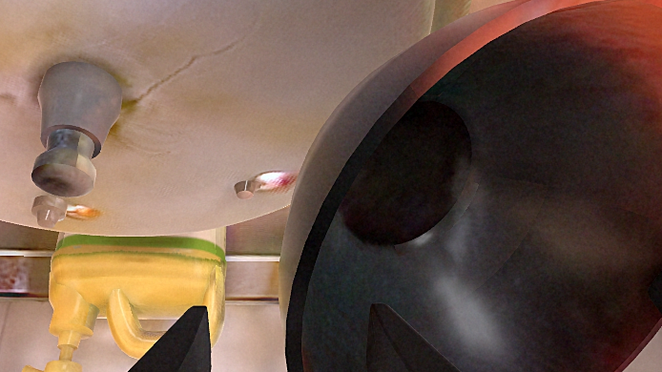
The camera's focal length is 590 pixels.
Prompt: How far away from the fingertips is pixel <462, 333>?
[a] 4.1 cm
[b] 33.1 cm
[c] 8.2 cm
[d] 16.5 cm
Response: c

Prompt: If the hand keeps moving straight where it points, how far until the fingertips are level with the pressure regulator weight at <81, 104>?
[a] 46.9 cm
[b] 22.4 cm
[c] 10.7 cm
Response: c

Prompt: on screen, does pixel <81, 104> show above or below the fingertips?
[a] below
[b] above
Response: b

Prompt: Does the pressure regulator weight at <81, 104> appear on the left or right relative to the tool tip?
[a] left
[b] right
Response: a

